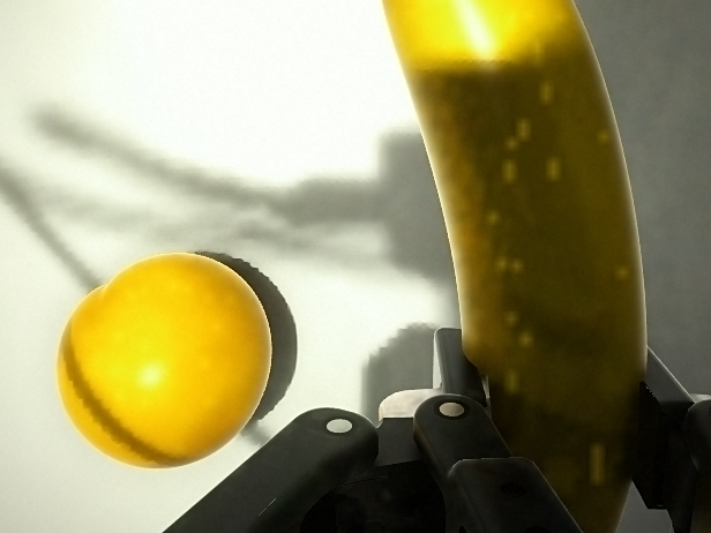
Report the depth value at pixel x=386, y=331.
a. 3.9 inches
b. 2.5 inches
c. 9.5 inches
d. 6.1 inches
c. 9.5 inches

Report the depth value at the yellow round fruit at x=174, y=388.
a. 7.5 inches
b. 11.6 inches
a. 7.5 inches

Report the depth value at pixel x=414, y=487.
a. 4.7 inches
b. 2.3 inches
a. 4.7 inches

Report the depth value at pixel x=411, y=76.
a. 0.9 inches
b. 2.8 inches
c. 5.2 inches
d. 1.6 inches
c. 5.2 inches

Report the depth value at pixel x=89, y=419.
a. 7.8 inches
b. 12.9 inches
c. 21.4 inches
a. 7.8 inches

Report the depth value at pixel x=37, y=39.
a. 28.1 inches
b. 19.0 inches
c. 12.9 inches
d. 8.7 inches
d. 8.7 inches

